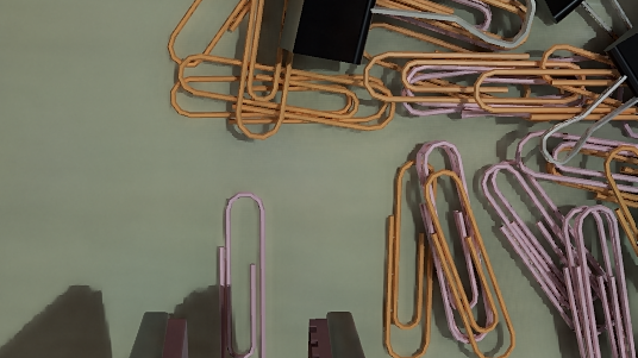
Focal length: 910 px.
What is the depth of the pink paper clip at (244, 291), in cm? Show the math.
True span ~ 1.0 cm
Opposite edges: (219, 291), (265, 291)
Apparent span = 265 - 219 = 46 px
Distance = focal length * true span / apparent span = 910 * 1.0 / 46 = 19.8 cm
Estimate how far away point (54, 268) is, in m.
0.206
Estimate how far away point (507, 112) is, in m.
0.187
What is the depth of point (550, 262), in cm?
20.4
